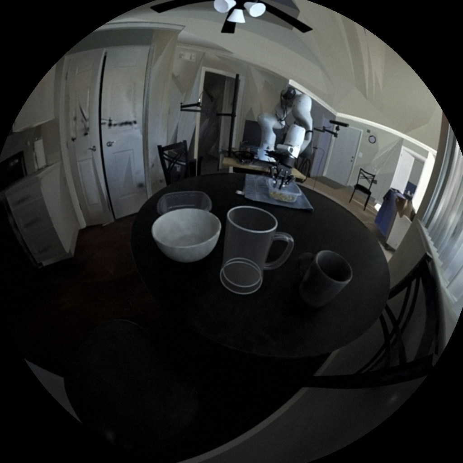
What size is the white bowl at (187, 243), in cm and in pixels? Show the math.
Actual span ≈ 14.4 cm
Edges: (152, 235), (219, 235)
Apparent span = 219 - 152 = 67 px
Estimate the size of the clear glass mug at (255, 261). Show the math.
Actual span ≈ 16.9 cm
Edges: (252, 292), (262, 209)
Apparent span = √((262 - 252)² + (292 - 209)²) = 84 px
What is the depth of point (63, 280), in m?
0.93
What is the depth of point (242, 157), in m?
1.41
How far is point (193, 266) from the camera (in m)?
0.38
